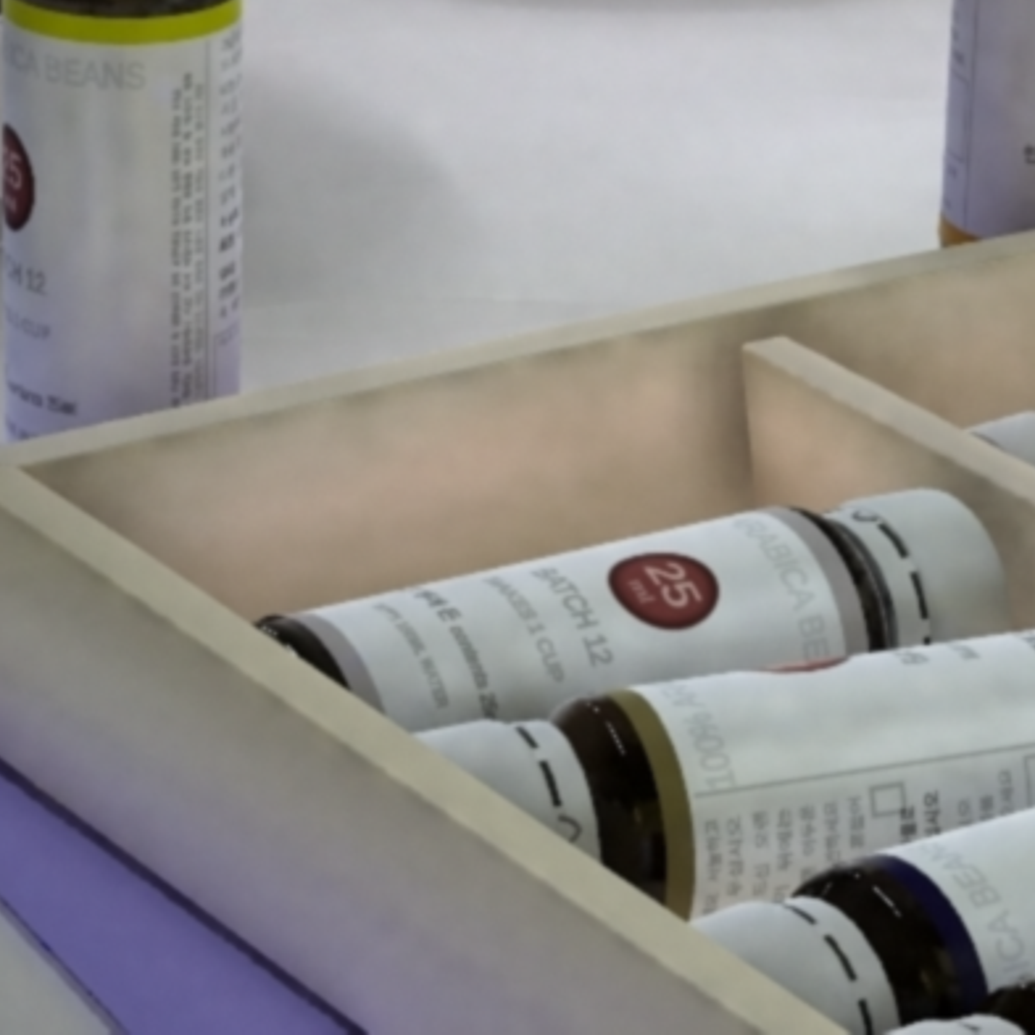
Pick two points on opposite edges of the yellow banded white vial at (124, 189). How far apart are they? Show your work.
True size ≈ 2.4 cm
Endpoints: (3, 189), (241, 189)
Size in the image = 241 - 3 = 238 px
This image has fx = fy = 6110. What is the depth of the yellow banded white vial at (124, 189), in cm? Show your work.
Depth = focal length × true size / size in the image = 6110 × 2.4 / 238 = 61.6 cm
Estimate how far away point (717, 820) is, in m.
0.53
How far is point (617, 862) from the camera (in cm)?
53.0
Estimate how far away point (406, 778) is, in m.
0.52
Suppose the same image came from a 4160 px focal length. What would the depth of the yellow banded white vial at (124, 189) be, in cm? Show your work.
Depth = focal length × true size / size in the image = 4160 × 2.4 / 238 = 41.9 cm
